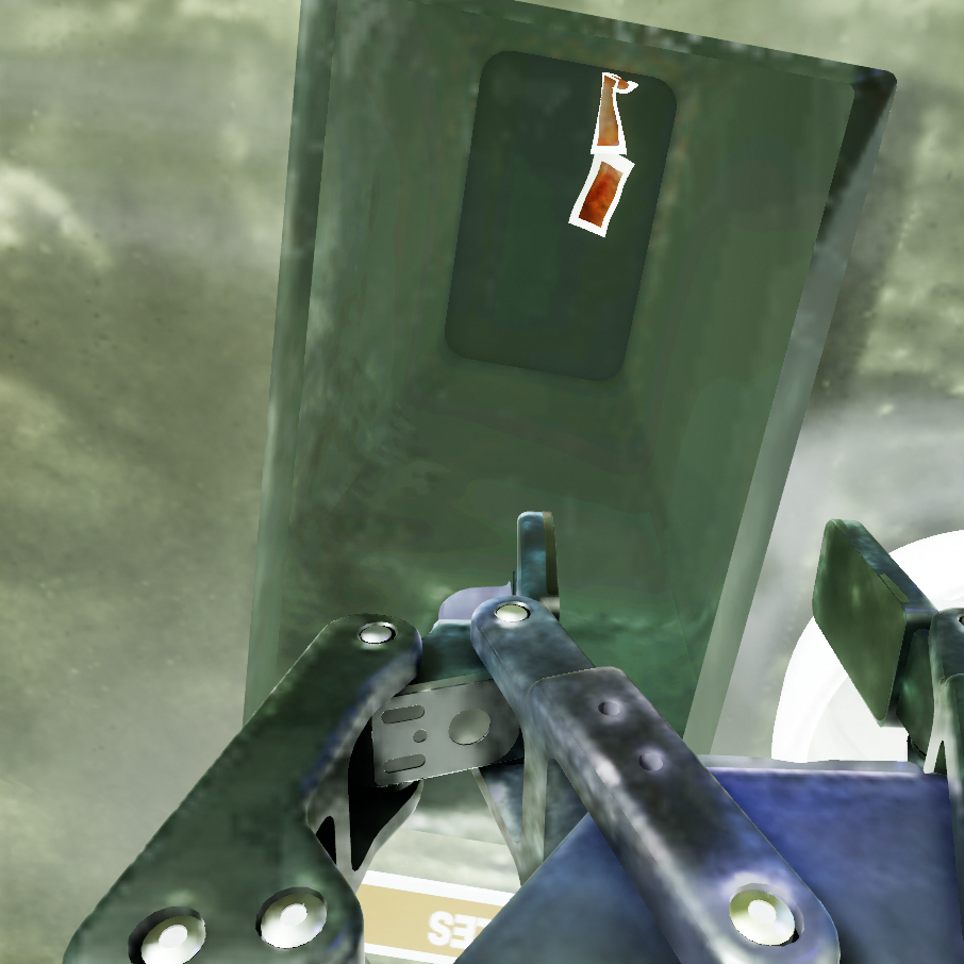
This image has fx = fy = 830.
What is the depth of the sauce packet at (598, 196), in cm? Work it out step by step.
Actual size ~ 8.4 cm
Edges: (586, 228), (616, 154)
Apparent size = sqrt((616 - 586)**2 + (228 - 154)**2) = 80 px
Depth = focal length * actual size / apparent size = 830 * 8.4 / 80 = 87.2 cm
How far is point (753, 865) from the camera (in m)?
0.07
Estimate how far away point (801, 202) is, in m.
0.42
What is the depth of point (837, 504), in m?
0.22
